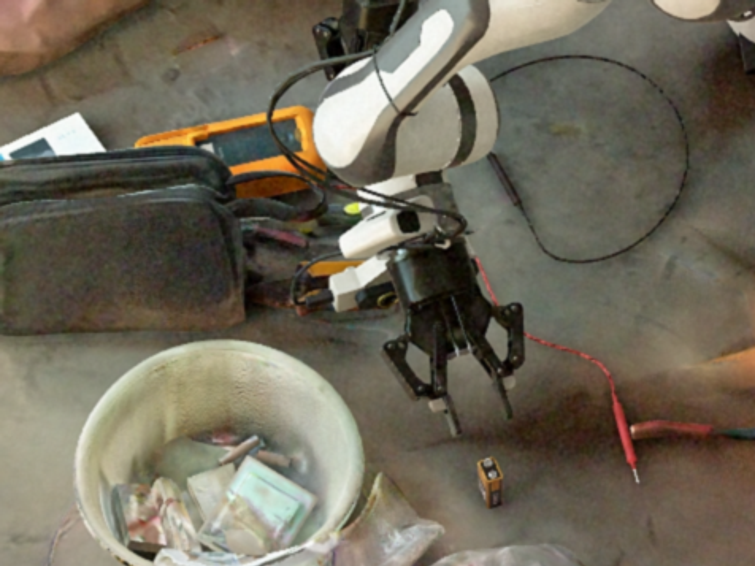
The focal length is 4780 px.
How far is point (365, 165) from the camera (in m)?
4.301
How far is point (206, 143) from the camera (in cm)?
469.5
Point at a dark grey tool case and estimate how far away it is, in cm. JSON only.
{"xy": [137, 221], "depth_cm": 449.9}
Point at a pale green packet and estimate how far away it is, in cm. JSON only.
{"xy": [279, 508], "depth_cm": 446.4}
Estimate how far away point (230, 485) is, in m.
4.464
